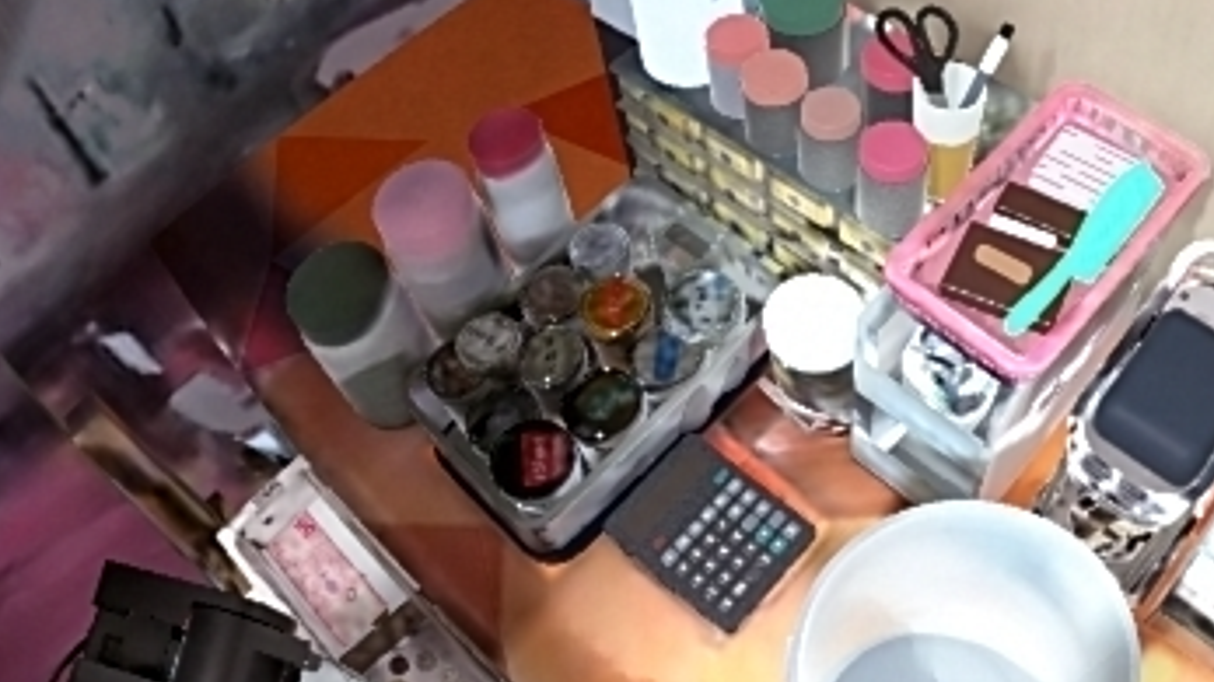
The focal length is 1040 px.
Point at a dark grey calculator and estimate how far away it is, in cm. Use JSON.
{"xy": [746, 543], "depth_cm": 84.0}
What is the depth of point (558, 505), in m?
0.78
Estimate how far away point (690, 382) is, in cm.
83.9
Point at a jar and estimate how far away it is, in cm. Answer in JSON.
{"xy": [442, 208], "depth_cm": 83.9}
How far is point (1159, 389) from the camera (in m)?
0.71
